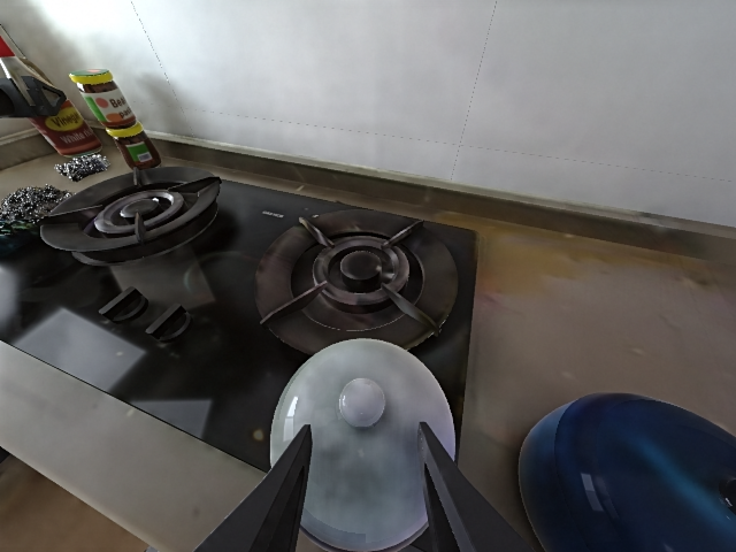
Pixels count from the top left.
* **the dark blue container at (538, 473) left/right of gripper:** right
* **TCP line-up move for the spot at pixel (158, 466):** left: 186 mm, then down: 130 mm
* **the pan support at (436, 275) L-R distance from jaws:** right: 88 mm
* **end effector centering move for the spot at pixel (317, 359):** left: 30 mm, then up: 4 mm
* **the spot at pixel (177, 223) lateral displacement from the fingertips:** left: 286 mm
